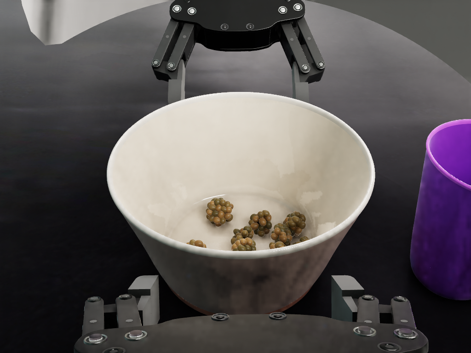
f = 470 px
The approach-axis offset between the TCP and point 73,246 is 9.5 cm.
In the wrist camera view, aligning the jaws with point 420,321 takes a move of 9.2 cm right and 3.0 cm down.
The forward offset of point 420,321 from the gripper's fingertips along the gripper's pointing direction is 5.1 cm.
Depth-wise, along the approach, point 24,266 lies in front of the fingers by 8.2 cm.
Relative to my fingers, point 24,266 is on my left.
